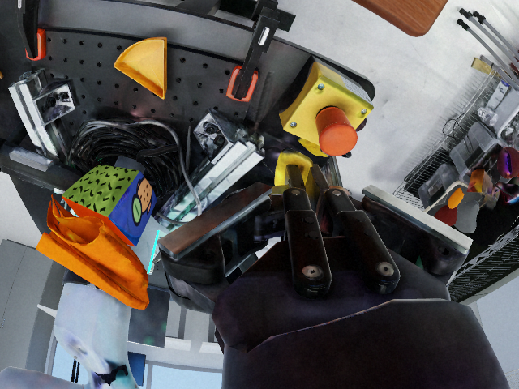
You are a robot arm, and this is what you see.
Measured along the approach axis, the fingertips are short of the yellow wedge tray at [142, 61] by 12.7 cm.
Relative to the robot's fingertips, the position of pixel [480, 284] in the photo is lower.
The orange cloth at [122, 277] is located 24.0 cm from the end effector's fingertips.
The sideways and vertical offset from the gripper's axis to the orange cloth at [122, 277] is 18.8 cm left and 14.5 cm down.
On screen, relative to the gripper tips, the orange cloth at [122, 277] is lower.
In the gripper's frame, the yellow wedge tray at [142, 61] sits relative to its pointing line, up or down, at 8.0 cm up.
